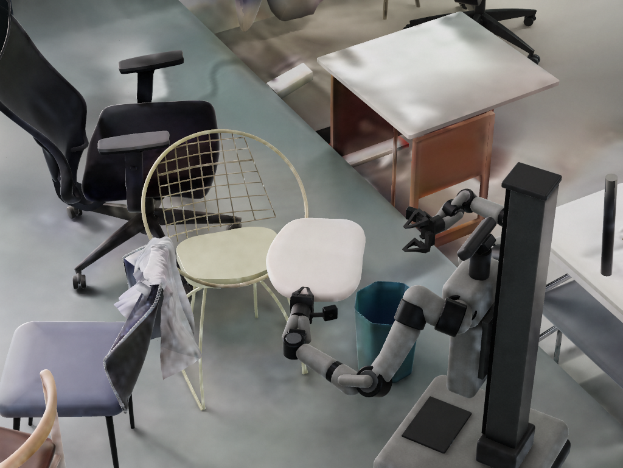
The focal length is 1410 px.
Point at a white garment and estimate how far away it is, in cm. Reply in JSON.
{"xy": [174, 317], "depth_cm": 413.1}
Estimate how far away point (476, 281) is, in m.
3.953
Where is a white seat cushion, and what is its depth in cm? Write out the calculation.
Position in the image: (297, 258)
Endpoints: (267, 252), (362, 264)
Span in the image = sqrt((362 - 267)^2 + (264 - 252)^2) = 96 px
Actual span ≈ 30.0 cm
Depth = focal length * actual span / span in the image = 1410 * 30.0 / 96 = 440.6 cm
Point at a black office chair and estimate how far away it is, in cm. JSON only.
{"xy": [36, 107], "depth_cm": 506.8}
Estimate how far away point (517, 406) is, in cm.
412.0
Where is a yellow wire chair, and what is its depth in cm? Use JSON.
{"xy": [239, 266], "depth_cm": 465.0}
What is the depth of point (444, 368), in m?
4.914
